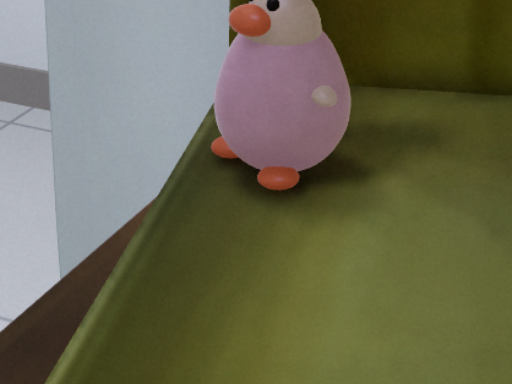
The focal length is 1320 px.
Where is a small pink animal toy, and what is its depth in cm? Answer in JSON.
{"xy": [259, 111], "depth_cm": 25.8}
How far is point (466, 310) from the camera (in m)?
0.219
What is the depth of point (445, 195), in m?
0.258
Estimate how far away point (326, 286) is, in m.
0.228
